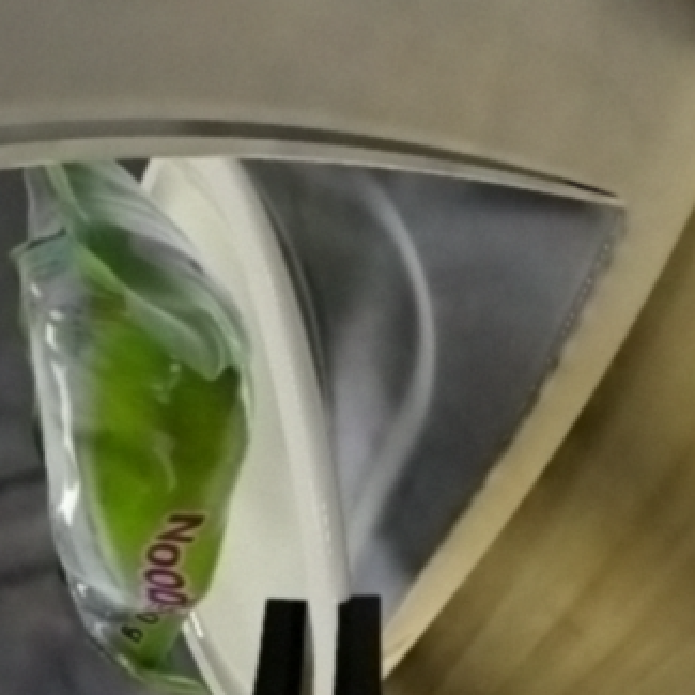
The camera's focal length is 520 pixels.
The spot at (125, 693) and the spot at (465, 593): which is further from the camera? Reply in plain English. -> As for the spot at (125, 693) and the spot at (465, 593), the farther away is the spot at (125, 693).
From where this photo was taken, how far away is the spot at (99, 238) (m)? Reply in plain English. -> From the viewpoint of this photo, the spot at (99, 238) is 0.082 m away.
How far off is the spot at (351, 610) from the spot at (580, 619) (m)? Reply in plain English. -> The vector from the spot at (580, 619) to the spot at (351, 610) has a length of 0.091 m.
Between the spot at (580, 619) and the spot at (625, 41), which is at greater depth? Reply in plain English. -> Out of the spot at (580, 619) and the spot at (625, 41), the one further from the camera is the spot at (580, 619).
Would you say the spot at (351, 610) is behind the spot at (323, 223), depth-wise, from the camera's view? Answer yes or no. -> no
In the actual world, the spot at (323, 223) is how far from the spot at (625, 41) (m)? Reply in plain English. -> The Euclidean distance from the spot at (323, 223) to the spot at (625, 41) measures 0.101 m.
